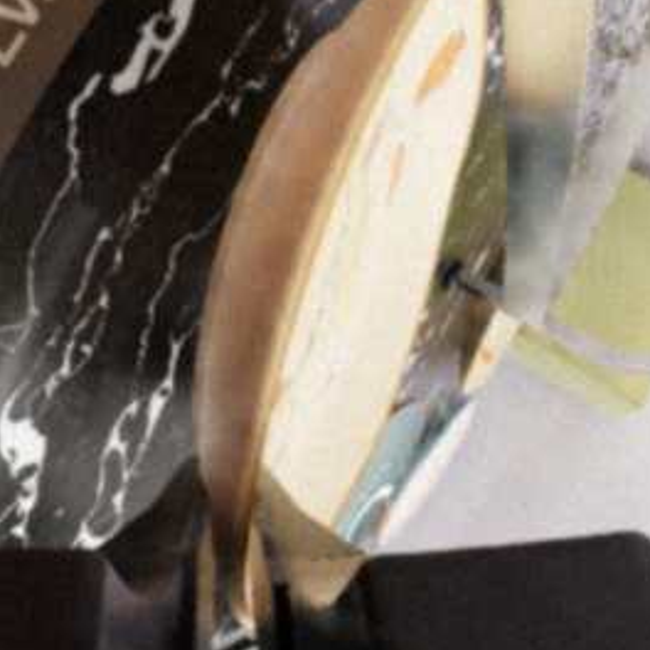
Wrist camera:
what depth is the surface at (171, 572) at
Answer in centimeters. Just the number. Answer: 7.6
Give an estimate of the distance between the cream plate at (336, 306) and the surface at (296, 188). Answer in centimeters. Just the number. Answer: 11.1
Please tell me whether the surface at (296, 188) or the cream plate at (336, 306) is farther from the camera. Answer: cream plate at (336, 306)
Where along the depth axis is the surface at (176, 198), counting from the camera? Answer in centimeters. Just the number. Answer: 19.1
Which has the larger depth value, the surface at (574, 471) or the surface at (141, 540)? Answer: surface at (574, 471)
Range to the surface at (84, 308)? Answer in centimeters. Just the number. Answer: 17.9
